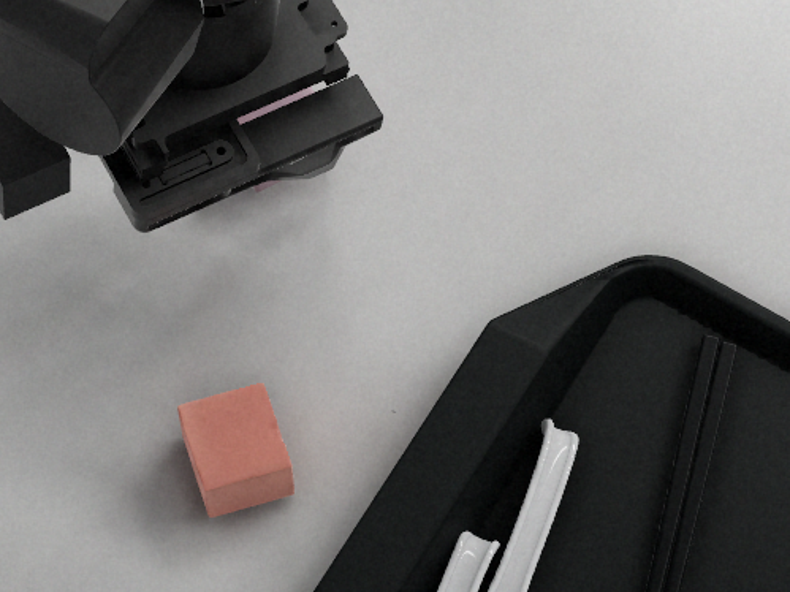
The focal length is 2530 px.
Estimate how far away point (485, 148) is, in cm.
102.9
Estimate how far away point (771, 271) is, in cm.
100.7
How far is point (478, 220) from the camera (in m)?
1.02
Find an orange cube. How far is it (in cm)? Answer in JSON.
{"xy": [222, 444], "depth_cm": 94.3}
